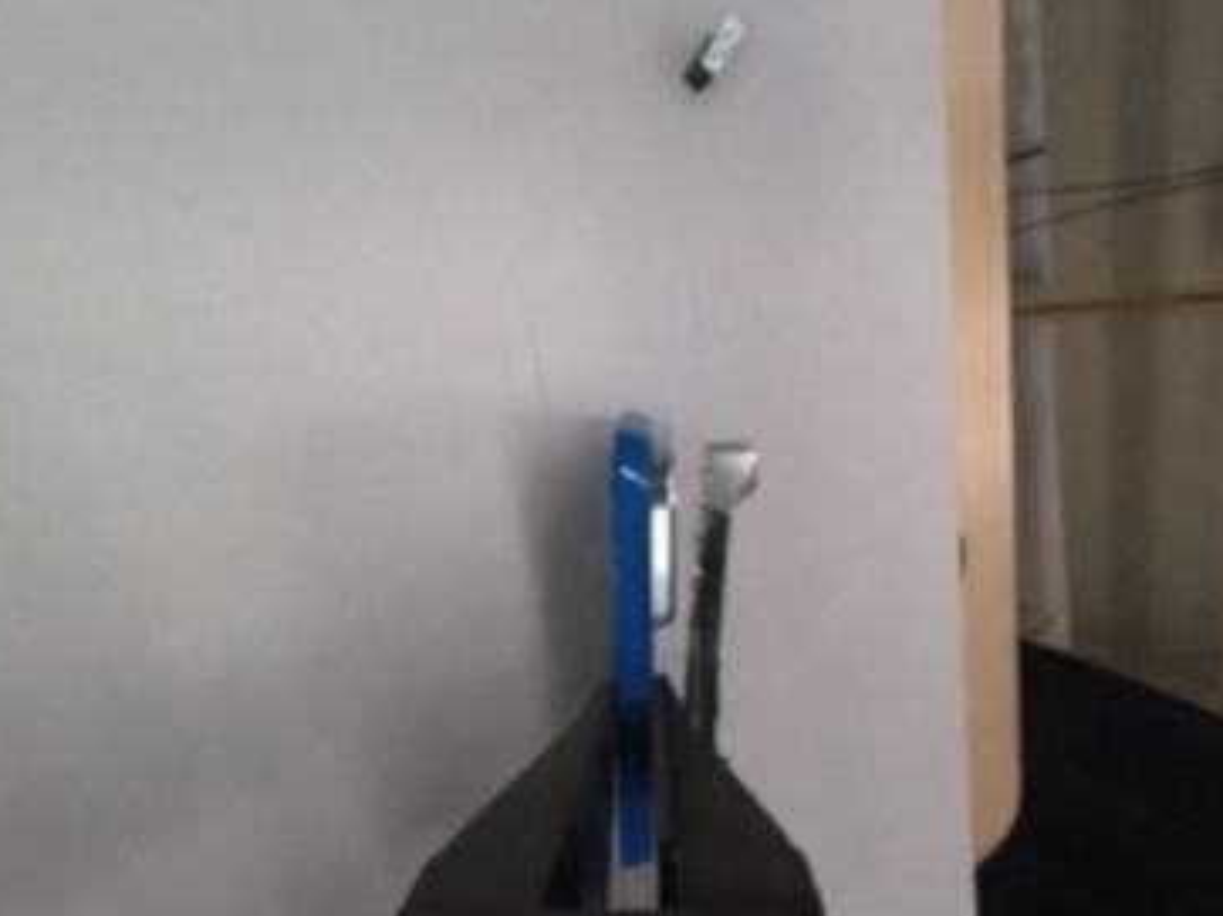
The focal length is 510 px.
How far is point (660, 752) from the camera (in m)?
0.114
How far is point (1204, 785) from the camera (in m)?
0.884
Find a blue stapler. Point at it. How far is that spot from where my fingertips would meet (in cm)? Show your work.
Where the fingertips would meet: at (637, 720), depth ~ 15.3 cm
Blue stapler: at (636, 599), depth ~ 13.3 cm
Forward = object depth - fingertip depth = 13.3 - 15.3 = -2.0 cm
Right of the fingertips ~ 0.1 cm
Down from the fingertips ~ -4.4 cm
Total distance = sqrt(forward**2 + right**2 + down**2) = sqrt((-2.0)**2 + 0.1**2 + (-4.4)**2) = 4.8 cm
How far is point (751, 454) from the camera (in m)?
0.149
